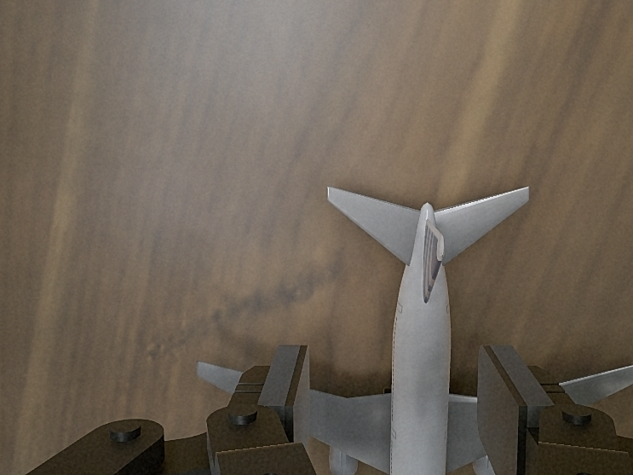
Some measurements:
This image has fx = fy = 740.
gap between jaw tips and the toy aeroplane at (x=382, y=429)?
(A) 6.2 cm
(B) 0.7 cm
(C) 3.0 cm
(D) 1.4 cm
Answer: (A)
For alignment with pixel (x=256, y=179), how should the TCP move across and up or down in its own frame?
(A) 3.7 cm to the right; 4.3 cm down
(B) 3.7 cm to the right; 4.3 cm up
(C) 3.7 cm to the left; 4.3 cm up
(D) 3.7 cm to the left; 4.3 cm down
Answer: (C)
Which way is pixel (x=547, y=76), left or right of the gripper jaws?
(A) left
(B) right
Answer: (B)
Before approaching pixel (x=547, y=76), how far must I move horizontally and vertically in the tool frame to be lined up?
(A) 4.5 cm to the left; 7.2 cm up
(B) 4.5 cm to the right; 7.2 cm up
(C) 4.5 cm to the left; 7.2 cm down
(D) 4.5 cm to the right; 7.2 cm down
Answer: (B)
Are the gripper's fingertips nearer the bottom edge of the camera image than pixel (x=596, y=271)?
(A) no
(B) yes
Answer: (B)
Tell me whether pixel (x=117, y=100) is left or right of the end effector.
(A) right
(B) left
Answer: (B)
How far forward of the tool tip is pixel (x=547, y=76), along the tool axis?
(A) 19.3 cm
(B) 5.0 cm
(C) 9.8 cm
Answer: (B)
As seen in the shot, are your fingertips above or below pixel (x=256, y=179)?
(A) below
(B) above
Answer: (A)
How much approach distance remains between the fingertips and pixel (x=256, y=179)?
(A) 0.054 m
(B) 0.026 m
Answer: (A)
